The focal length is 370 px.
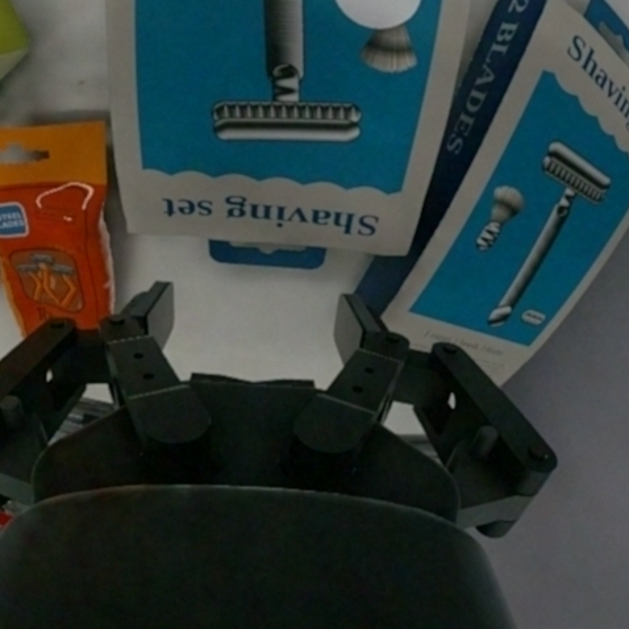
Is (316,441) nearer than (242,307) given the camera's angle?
Yes

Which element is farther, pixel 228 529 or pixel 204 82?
pixel 204 82

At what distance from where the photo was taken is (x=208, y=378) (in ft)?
0.286

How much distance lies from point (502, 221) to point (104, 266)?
0.179 m

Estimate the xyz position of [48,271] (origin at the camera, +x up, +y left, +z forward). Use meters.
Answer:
(0.019, 0.131, 0.148)

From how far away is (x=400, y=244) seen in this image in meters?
0.142

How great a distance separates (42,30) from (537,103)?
19.8cm

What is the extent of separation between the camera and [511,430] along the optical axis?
0.255 ft

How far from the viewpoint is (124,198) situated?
4.60 inches

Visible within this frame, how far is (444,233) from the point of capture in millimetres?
139

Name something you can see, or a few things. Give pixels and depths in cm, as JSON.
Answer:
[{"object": "orange razor bag", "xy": [74, 275], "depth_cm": 15.3}]

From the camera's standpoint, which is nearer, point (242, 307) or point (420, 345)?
point (420, 345)

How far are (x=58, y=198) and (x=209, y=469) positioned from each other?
0.125m

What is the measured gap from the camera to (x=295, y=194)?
124 millimetres

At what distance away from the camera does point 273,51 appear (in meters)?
0.090

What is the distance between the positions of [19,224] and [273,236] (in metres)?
0.114

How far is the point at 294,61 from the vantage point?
9.3 centimetres

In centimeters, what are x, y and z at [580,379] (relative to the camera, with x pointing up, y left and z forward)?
(-5.6, -21.9, 24.8)
